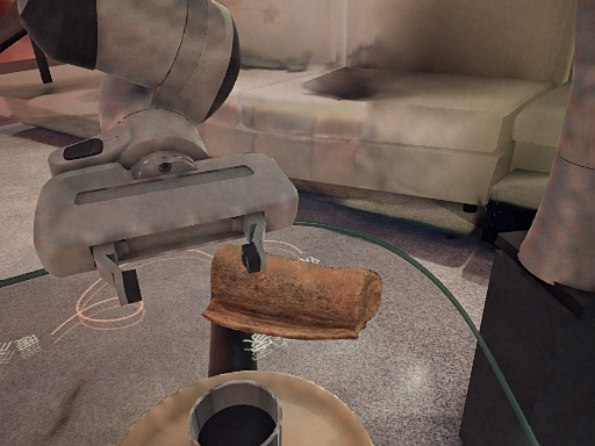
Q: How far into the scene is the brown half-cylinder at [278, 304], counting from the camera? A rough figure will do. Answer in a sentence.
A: The brown half-cylinder at [278, 304] sits about 50 centimetres away.
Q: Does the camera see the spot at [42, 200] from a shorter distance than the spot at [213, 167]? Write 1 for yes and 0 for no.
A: 1
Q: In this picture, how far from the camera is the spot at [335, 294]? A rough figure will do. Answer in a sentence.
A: It's 46 centimetres away.
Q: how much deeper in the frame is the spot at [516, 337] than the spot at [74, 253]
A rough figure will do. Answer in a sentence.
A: It's 27 centimetres deeper.
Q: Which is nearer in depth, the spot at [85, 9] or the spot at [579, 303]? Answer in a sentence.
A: The spot at [85, 9] is in front.
